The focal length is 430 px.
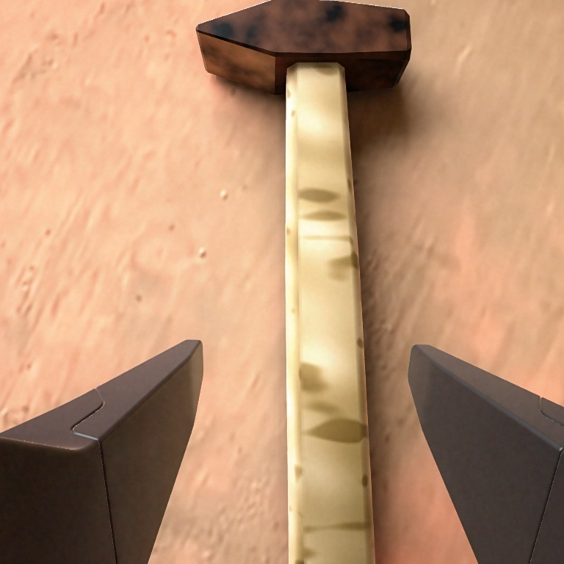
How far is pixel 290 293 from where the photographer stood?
5.19 inches

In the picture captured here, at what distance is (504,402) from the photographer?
0.07 metres

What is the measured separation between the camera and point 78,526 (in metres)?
0.05

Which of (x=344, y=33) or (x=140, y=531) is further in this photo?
(x=344, y=33)

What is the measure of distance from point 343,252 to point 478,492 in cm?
7.4

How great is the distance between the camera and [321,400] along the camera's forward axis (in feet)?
0.41

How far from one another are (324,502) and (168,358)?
0.07 metres

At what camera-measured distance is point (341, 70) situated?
14.4 centimetres

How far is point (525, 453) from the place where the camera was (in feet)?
0.21

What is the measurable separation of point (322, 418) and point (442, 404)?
4.3 cm

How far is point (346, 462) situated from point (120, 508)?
7.4cm

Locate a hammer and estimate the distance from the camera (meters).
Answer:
(319,182), 0.135 meters

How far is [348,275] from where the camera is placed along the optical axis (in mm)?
131

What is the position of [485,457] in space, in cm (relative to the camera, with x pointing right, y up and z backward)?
(3.6, -3.1, -7.5)

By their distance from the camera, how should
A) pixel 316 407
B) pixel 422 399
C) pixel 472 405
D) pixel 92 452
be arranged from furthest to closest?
pixel 316 407, pixel 422 399, pixel 472 405, pixel 92 452

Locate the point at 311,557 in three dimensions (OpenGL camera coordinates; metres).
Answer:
(0.008, -0.077, -0.119)

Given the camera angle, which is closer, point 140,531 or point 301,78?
point 140,531

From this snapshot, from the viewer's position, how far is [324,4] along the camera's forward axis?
142 millimetres
